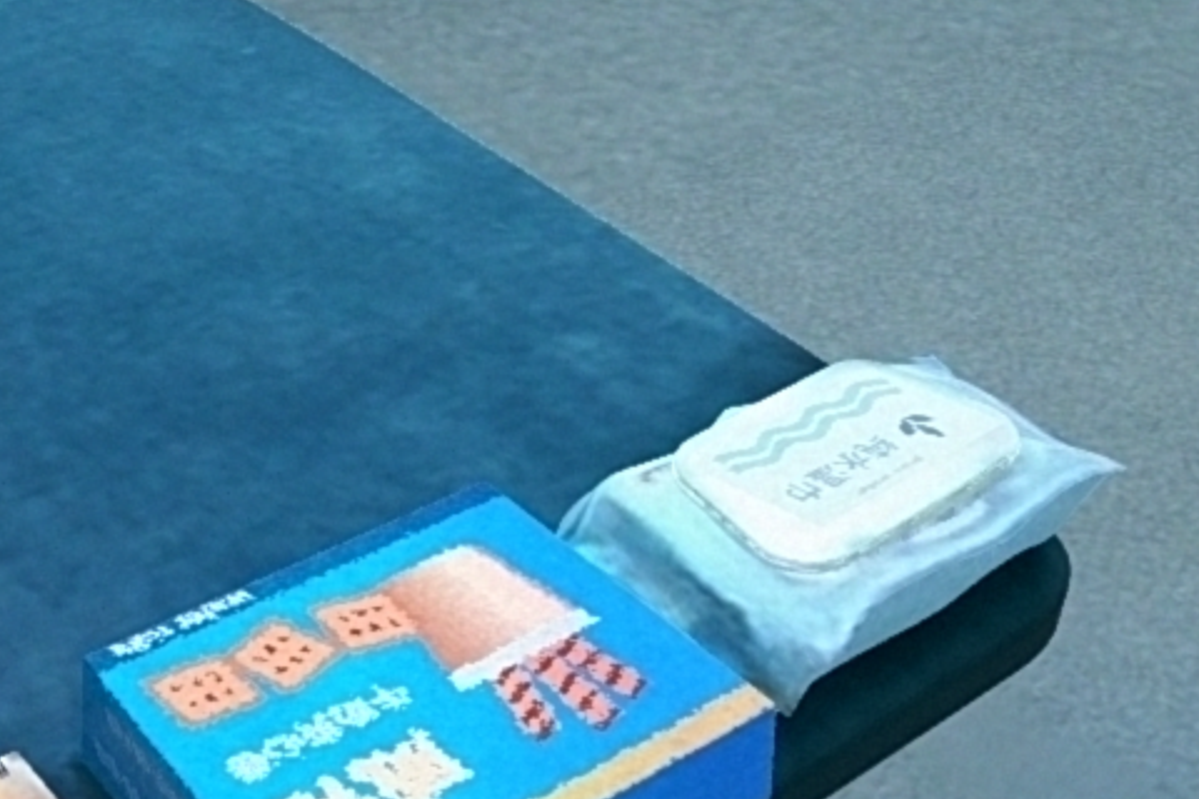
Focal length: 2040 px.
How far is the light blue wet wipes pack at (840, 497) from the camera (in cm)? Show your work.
True size ≈ 9.5 cm
Edge pixels: (772, 397), (923, 618)
Size in the image = √((923 - 772)² + (618 - 397)²) = 268 px
Distance = focal length × true size / size in the image = 2040 × 9.5 / 268 = 72.3 cm
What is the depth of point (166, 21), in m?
1.074
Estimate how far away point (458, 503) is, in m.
0.696
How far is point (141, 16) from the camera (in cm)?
107.8
